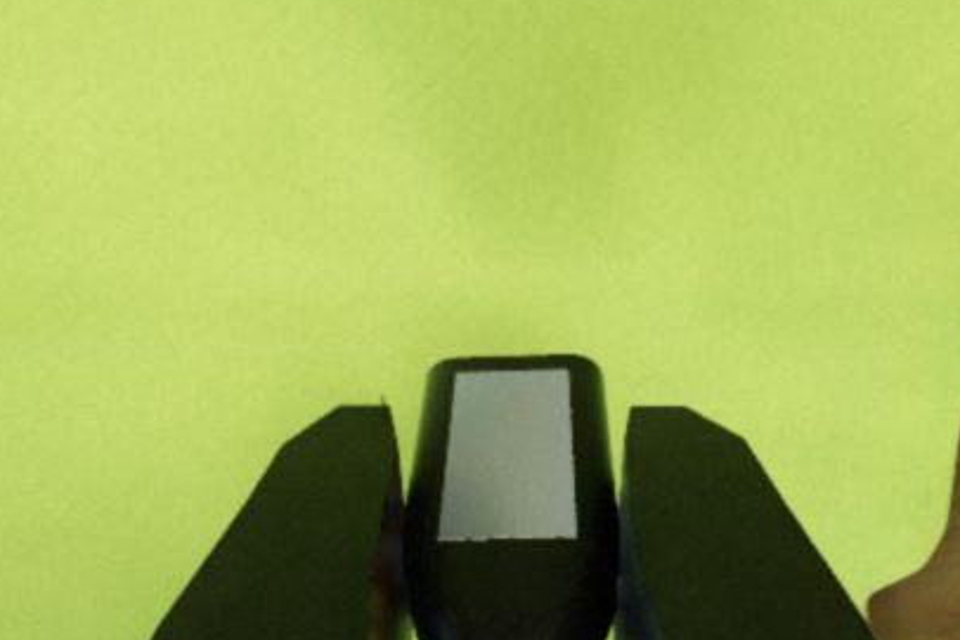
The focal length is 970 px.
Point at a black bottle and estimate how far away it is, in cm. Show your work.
Pixel: (476, 549)
Edges: (402, 536), (619, 536)
Size in pixels = 619 - 402 = 217 px
Actual size: about 2.1 cm
Depth = focal length * actual size / size in pixels = 970 * 2.1 / 217 = 9.4 cm
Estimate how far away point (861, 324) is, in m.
0.144
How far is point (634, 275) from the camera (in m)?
0.138
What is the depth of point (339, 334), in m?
0.144
